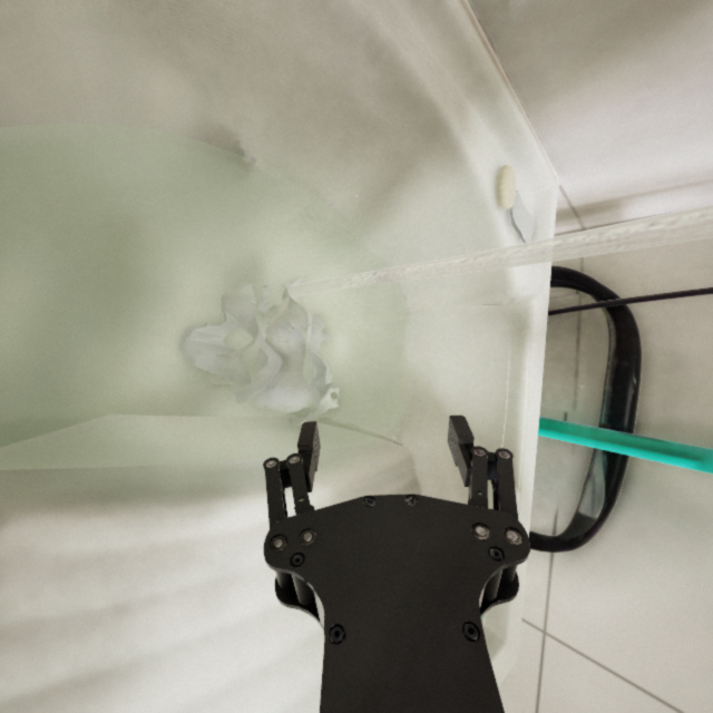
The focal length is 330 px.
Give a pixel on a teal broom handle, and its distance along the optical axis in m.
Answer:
[685,458], 0.354 m

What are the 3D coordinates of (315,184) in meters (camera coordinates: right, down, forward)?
(-0.035, -0.147, 0.285)

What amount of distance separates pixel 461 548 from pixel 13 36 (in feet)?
0.892

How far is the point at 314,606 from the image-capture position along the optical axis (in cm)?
11.7

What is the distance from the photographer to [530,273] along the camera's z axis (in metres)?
0.381

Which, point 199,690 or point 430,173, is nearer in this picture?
point 199,690

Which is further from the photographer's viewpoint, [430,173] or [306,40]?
[430,173]

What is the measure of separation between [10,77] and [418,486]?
0.405 metres

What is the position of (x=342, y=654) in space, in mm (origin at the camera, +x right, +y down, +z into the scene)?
(-4, 78, 87)

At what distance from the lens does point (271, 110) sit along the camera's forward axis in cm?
22.7

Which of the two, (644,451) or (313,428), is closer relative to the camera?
(313,428)

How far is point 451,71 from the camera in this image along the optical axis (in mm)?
252

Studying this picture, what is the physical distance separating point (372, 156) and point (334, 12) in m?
0.097

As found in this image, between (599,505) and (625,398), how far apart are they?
140 millimetres

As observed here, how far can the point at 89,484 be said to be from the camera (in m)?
0.182

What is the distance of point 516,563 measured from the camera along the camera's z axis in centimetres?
10.5

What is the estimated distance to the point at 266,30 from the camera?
7.31 inches

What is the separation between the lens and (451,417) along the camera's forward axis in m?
0.174
